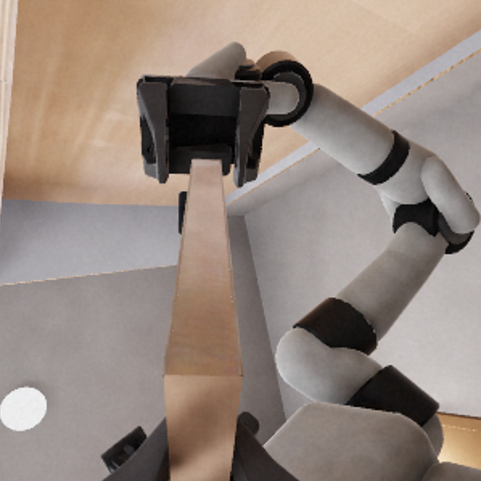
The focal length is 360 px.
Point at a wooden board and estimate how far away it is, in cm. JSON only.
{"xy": [209, 430], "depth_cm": 7.7}
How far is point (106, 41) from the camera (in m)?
0.780
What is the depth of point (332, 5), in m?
0.781
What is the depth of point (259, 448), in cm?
8.3
